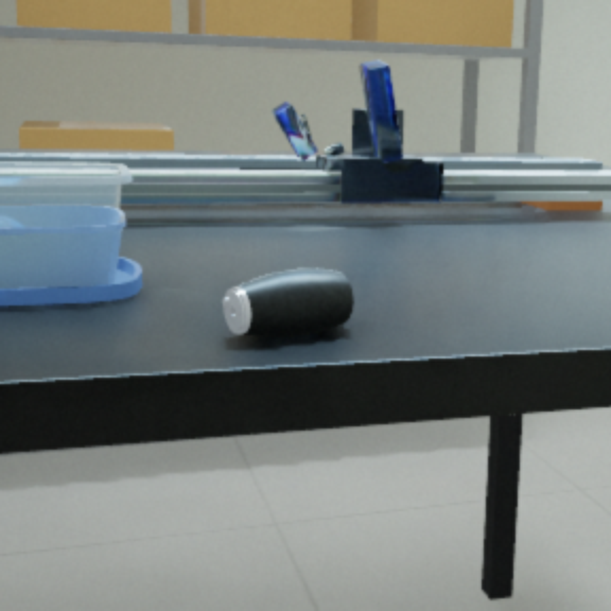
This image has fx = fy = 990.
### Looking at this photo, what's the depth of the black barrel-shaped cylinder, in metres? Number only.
0.387

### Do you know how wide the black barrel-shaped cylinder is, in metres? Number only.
0.026

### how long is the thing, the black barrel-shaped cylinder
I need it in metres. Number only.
0.053

